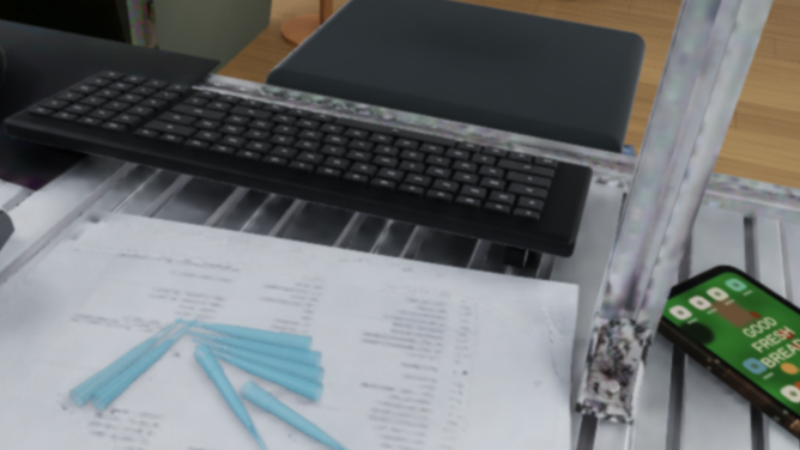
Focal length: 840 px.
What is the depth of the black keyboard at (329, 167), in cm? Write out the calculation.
Real span ≈ 35.5 cm
Endpoints: (38, 102), (580, 223)
Span in the image = sqrt((580 - 38)^2 + (223 - 102)^2) = 555 px
Depth = focal length * real span / span in the image = 840 * 35.5 / 555 = 53.7 cm
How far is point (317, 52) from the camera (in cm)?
135.3
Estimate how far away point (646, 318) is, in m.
0.399
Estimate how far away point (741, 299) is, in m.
0.468
